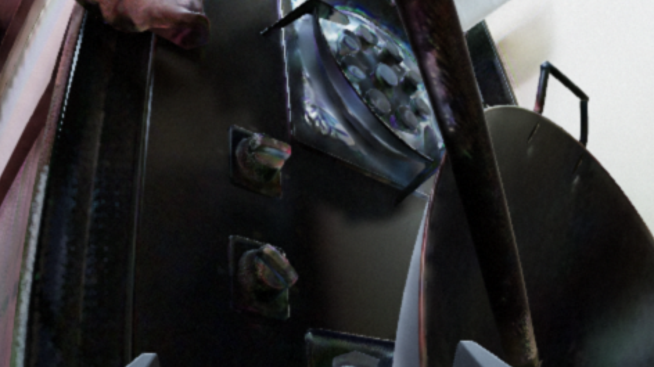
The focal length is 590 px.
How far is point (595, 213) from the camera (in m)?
0.45
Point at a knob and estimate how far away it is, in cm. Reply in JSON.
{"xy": [270, 267], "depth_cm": 37.4}
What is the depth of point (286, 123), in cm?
48.7
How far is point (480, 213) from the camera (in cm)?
25.8
